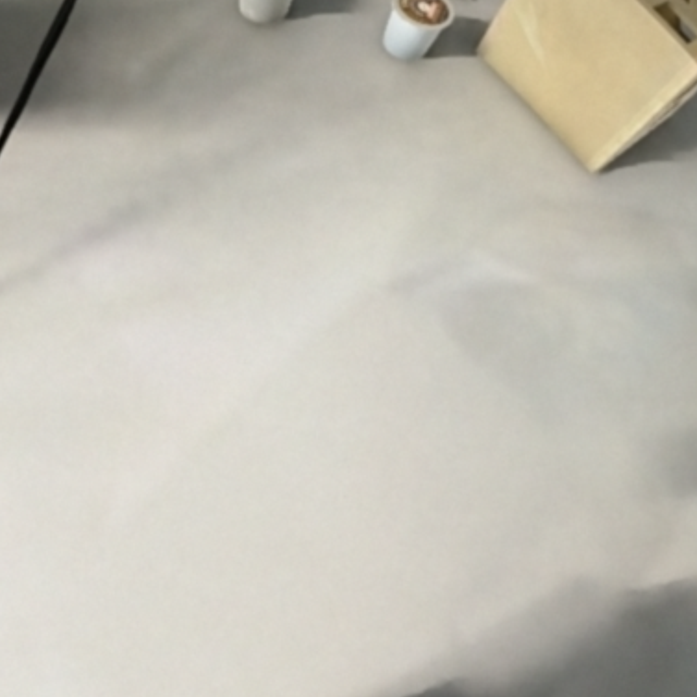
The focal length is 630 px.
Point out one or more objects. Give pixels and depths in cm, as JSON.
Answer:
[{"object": "coffee pod", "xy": [431, 8], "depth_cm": 41.2}, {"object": "wooden shape sorter cube", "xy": [586, 60], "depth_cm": 38.8}]

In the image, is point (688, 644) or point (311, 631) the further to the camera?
point (688, 644)

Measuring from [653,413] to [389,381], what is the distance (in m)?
0.20

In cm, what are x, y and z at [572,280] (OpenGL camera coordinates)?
(15.7, 4.9, -42.1)

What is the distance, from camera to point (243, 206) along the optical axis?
15.21 inches

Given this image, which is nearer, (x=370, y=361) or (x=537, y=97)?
(x=370, y=361)

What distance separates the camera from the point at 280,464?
0.35m

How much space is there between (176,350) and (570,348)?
25.5 centimetres

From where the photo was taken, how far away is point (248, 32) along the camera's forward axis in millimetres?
427

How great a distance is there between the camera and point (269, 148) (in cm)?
40.2

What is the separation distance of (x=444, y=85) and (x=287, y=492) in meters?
0.32

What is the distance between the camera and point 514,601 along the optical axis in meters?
0.35

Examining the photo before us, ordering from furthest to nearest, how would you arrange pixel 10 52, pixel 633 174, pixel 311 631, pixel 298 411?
pixel 633 174 > pixel 10 52 > pixel 298 411 > pixel 311 631

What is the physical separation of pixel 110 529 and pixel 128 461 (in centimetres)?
3.9

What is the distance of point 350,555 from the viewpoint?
0.34m

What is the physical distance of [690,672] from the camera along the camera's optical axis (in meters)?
0.35

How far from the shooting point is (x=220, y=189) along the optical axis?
1.268 feet

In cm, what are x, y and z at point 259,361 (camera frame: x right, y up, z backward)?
(-5.2, -0.7, -36.1)
